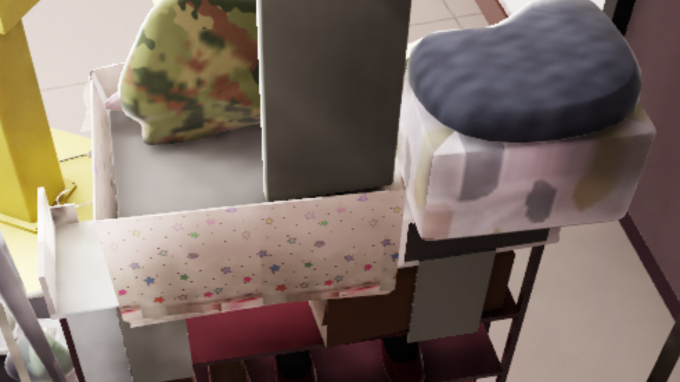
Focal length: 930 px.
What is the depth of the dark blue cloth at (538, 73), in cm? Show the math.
True span ~ 26.9 cm
Edges: (426, 110), (628, 45)
Apparent span = sqrt((628 - 426)**2 + (110 - 45)**2) = 212 px
Depth = focal length * true span / apparent span = 930 * 26.9 / 212 = 118.0 cm
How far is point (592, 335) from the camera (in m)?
2.233
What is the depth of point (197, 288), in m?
1.216
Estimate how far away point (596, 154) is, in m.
1.132
